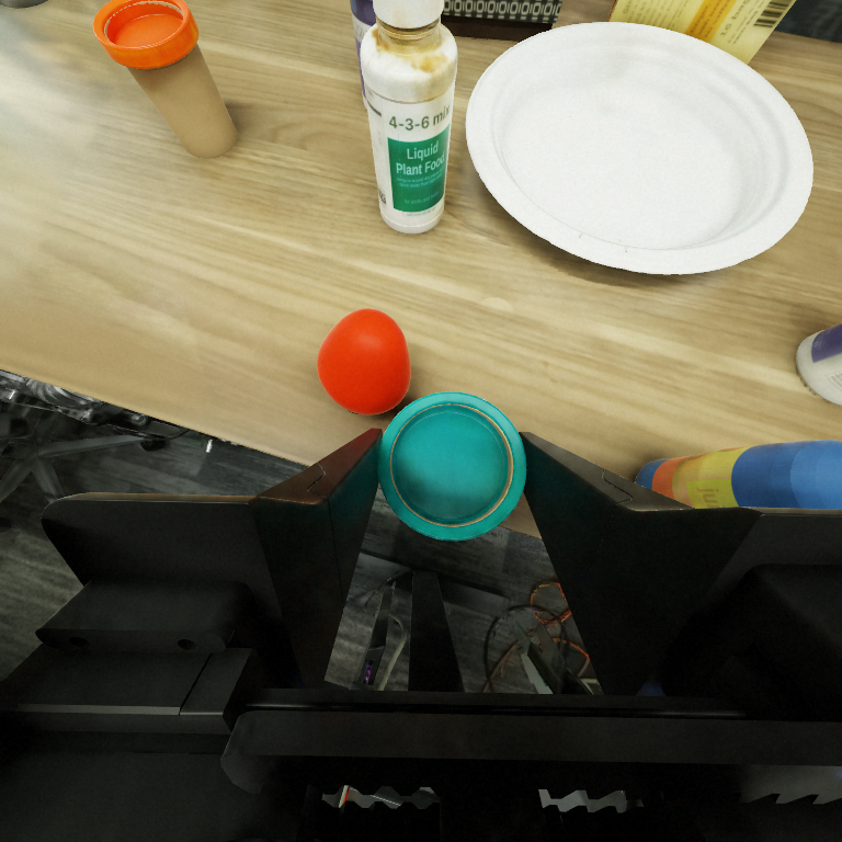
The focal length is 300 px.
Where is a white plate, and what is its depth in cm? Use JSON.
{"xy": [600, 127], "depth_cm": 21.6}
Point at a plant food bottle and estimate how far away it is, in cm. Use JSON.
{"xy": [395, 98], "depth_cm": 12.6}
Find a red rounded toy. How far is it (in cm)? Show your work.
Pixel: (382, 368)
Endpoints: (332, 328), (402, 398)
Span in the image = √((402 - 332)² + (398 - 328)²) = 99 px
Physical span ≈ 4.3 cm
Distance from the camera = focal length · physical span / span in the image = 300 · 4.3 / 99 = 13.0 cm
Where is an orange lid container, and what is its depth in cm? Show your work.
Pixel: (201, 127)
Endpoints: (162, 116), (219, 91)
Span in the image = √((219 - 162)² + (116 - 91)²) = 62 px
Physical span ≈ 3.9 cm
Distance from the camera = focal length · physical span / span in the image = 300 · 3.9 / 62 = 18.9 cm
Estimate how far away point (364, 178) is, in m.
0.204
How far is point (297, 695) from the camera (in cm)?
4.0
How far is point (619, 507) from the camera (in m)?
0.061
